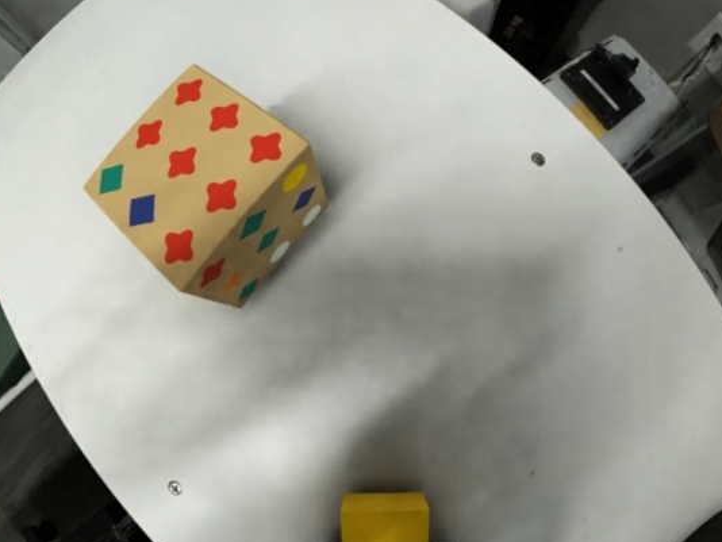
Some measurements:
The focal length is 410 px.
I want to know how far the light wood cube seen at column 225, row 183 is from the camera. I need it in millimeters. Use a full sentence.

The distance between the lens and the light wood cube seen at column 225, row 183 is 114 millimeters.

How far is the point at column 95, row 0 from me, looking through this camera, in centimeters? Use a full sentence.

From where the picture was taken, the point at column 95, row 0 is about 20.8 centimeters away.

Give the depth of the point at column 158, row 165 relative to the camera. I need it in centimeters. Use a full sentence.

Looking through the camera, the point at column 158, row 165 is about 11.6 centimeters away.

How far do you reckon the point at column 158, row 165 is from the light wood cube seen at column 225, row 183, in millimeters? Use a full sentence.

The distance separating the point at column 158, row 165 and the light wood cube seen at column 225, row 183 is roughly 25 millimeters.

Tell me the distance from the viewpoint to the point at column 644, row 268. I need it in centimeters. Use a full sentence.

From the viewpoint of this photo, the point at column 644, row 268 is 16.5 centimeters away.

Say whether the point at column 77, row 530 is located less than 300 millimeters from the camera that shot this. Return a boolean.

False

